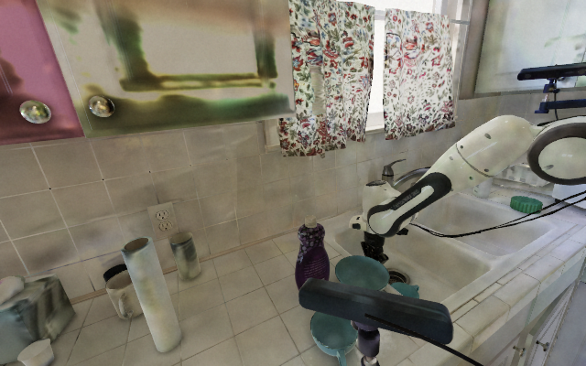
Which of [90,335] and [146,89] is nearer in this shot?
[146,89]

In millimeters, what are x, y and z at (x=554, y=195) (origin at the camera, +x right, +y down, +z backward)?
(1162, 55, -1032)

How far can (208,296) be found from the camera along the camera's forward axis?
2.192 feet

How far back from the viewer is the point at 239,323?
575mm

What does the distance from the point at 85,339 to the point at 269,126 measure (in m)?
0.75

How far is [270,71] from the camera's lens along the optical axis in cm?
46.8

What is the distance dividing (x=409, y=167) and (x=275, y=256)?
856 millimetres

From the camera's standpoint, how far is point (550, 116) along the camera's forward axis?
1278mm

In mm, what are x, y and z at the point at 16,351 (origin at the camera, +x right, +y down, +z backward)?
(-620, 378, -520)

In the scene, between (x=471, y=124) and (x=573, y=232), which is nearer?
(x=573, y=232)

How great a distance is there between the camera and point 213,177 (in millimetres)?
776

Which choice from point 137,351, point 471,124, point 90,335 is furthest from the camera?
point 471,124

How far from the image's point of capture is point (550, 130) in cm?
39.8

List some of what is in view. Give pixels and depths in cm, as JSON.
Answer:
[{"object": "tall whitish cylinder", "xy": [144, 272], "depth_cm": 45.5}, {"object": "purple dish soap bottle", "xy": [305, 269], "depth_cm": 58.9}, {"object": "greenish-grey cylinder", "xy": [187, 251], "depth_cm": 70.8}]

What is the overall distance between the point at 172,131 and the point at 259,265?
503mm

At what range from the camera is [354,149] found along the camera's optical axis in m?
1.02

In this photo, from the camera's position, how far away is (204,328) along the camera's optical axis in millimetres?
570

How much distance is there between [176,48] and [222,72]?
3.12 inches
